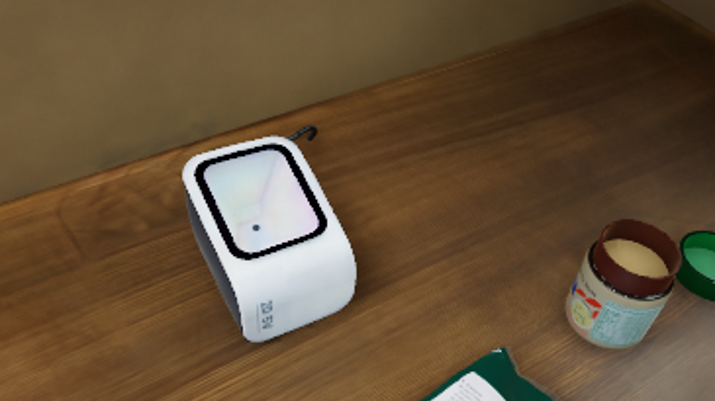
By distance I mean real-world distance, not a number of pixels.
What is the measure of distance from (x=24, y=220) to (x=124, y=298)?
11.9 centimetres

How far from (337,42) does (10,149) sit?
0.304 metres

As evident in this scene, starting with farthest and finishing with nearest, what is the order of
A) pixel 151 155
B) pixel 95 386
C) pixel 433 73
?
1. pixel 433 73
2. pixel 151 155
3. pixel 95 386

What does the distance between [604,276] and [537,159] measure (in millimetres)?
228

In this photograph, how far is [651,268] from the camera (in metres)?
0.479

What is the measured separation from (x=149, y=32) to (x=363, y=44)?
0.734 feet

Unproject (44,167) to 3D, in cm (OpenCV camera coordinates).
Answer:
(-25.2, -2.5, 58.3)

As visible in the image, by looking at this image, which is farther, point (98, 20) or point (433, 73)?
point (433, 73)

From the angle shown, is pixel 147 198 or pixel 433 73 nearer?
pixel 147 198

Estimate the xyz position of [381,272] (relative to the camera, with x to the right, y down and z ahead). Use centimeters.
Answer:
(2.0, 5.9, 54.5)

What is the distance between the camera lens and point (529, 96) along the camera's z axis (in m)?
0.758

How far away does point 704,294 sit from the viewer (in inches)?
21.38

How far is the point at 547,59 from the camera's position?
82.3 cm

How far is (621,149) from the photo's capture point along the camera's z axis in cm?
69.7

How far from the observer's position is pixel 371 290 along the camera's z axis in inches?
20.90

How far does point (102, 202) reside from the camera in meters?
0.584

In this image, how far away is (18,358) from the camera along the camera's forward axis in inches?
18.41

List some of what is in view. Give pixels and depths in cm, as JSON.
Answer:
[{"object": "white barcode scanner", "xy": [255, 229], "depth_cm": 51.7}, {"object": "jar", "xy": [643, 265], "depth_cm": 48.1}]
